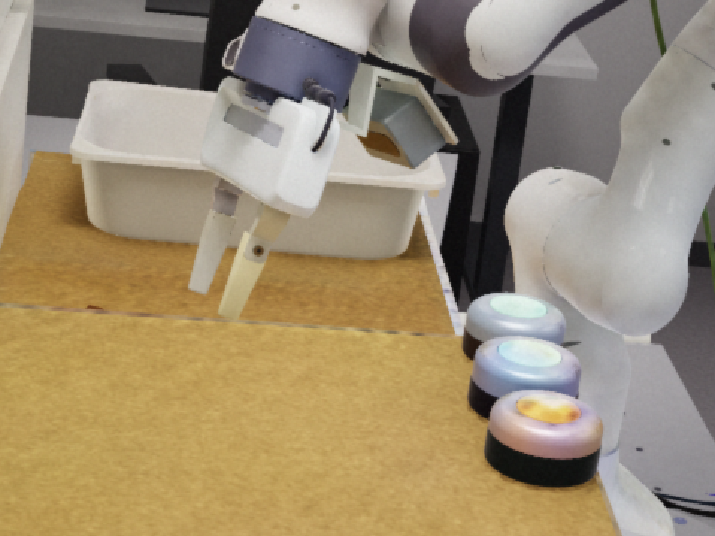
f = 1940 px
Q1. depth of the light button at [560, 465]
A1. 118.6 cm

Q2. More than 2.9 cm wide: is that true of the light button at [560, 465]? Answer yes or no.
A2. Yes

